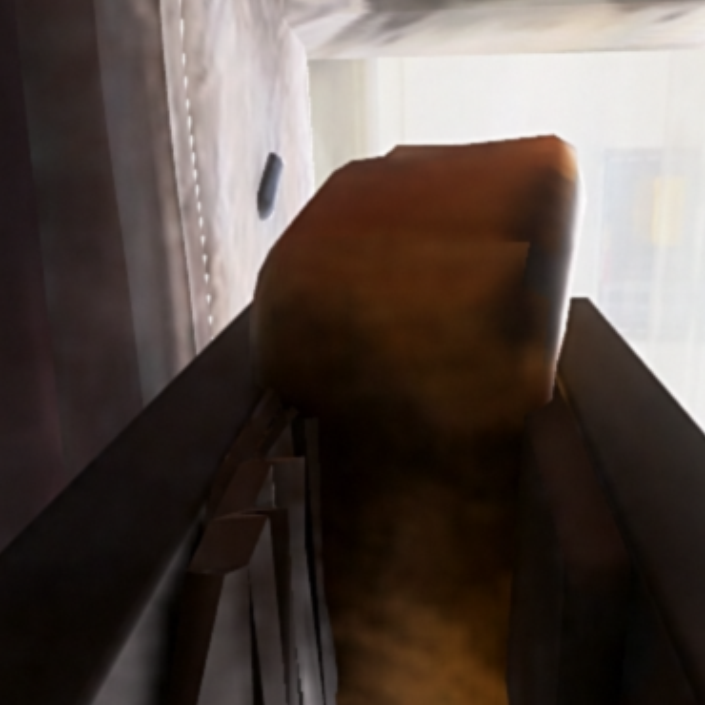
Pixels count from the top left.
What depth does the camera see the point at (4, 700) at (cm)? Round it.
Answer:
around 3 cm
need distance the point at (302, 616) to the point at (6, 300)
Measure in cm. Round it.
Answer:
around 11 cm
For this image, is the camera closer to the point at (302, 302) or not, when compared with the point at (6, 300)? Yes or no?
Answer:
yes
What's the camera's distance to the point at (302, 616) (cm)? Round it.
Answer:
around 5 cm
